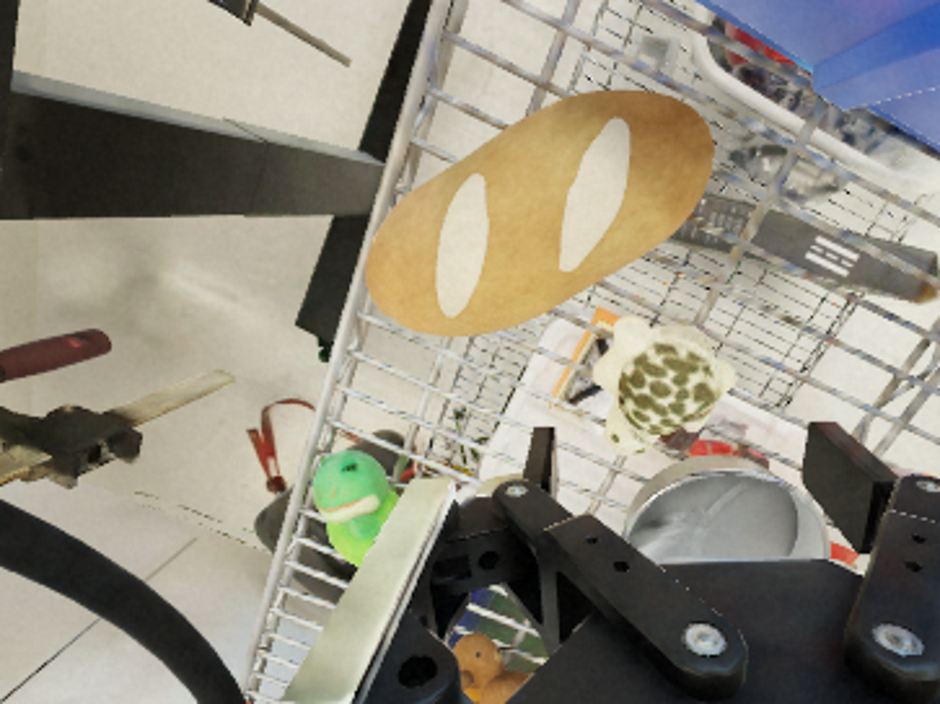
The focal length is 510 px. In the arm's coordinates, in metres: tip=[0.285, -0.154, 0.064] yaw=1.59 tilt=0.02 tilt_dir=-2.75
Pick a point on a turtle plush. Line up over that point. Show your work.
Turtle plush: at (659, 371)
Spot straight below the gripper: (656, 393)
Gap right in the image ≈ 0.001 m
Gap up in the image ≈ 0.010 m
Image right, in the arm's axes = (cos(yaw), sin(yaw)) = (cos(1.59), sin(1.59)) = (-0.019, 1.000)
Image up, in the arm's axes = (-sin(yaw), cos(yaw)) = (-1.000, -0.019)
Move = gap right × image right + gap up × image up = 0.001 × (-0.019, 1.000) + 0.010 × (-1.000, -0.019) = (-0.010, 0.001) m
Target = tip + move = (0.285, -0.154) + (-0.010, 0.001) = (0.275, -0.153) m
Distance to move = √((-0.010)² + 0.001²) = 0.010 m
Lined up already (within 0.02 m)? 0.010 < 0.02, so yes
